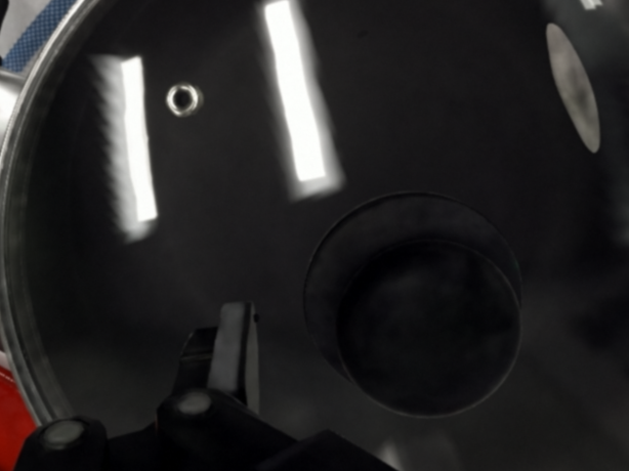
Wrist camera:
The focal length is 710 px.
sideways + vertical offset from gripper axis to point (7, 462)
Answer in mm. Reply in plain English.
I'd say 168 mm to the left and 153 mm down.
sideways + vertical offset from gripper axis to point (486, 228)
Answer in mm. Reply in plain English.
I'd say 17 mm to the right and 11 mm up.
Point (486, 228) — how far ahead of the fingertips along the approach axis? Answer in mm. Reply in plain English.
Approximately 26 mm.
What forward distance along the gripper's axis separates the fingertips from point (7, 462)? Answer in mm. Reply in plain English.
150 mm along the approach axis.
